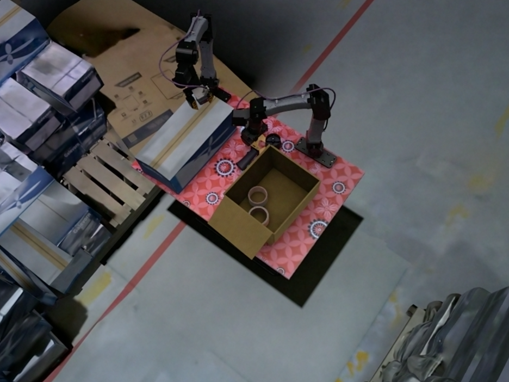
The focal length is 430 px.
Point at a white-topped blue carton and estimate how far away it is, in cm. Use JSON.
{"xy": [45, 73], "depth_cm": 246.5}
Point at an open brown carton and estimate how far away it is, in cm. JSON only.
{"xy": [272, 172], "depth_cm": 201.0}
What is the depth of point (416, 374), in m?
1.747
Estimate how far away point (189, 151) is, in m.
1.885
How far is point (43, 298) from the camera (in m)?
2.348
